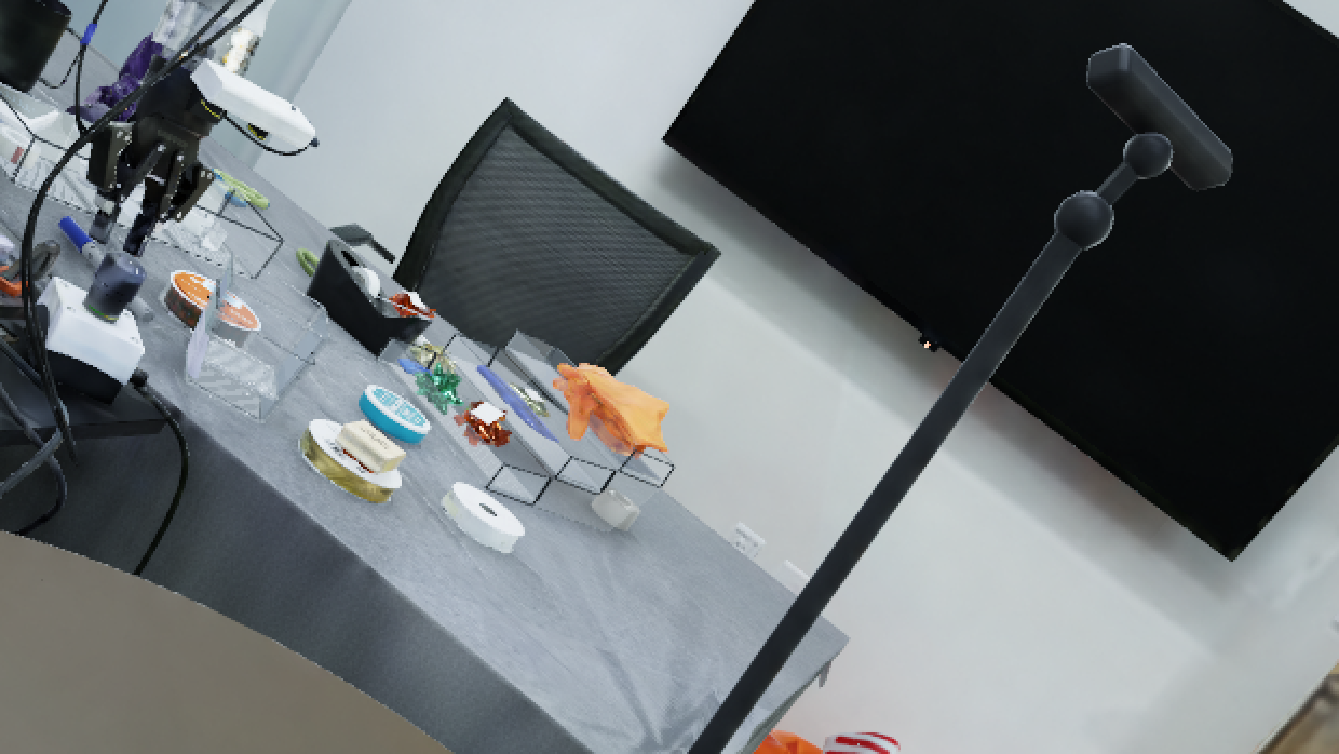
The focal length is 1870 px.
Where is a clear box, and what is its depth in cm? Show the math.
Pixel: (221, 353)
Edge pixels: (196, 326), (283, 399)
Apparent size = sqrt((283 - 196)^2 + (399 - 326)^2) = 114 px
Actual size ≈ 10.5 cm
Depth = focal length * actual size / apparent size = 1870 * 10.5 / 114 = 172.2 cm
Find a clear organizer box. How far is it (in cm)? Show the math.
Pixel: (601, 506)
Edge pixels: (447, 344), (622, 520)
Apparent size = sqrt((622 - 447)^2 + (520 - 344)^2) = 248 px
Actual size ≈ 28.4 cm
Depth = focal length * actual size / apparent size = 1870 * 28.4 / 248 = 214.1 cm
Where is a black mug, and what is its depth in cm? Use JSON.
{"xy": [7, 27], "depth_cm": 198.9}
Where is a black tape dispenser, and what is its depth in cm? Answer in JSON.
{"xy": [361, 310], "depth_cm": 209.2}
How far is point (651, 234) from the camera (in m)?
3.07
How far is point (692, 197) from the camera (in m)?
3.48
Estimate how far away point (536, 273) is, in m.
3.09
